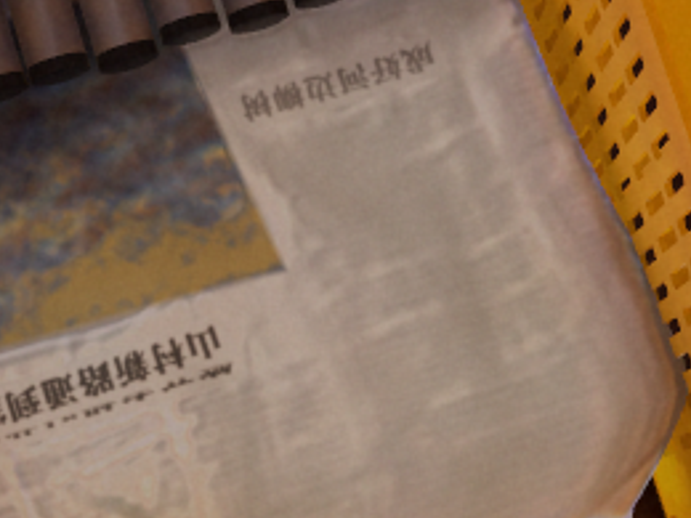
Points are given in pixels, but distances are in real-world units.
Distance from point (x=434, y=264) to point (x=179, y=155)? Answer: 103 millimetres
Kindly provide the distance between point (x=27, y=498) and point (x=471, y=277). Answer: 183 millimetres
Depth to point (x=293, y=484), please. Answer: 1084 millimetres
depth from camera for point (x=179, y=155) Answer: 1099 millimetres
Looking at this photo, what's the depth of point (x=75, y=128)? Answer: 1099 millimetres
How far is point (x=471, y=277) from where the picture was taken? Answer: 1096 millimetres
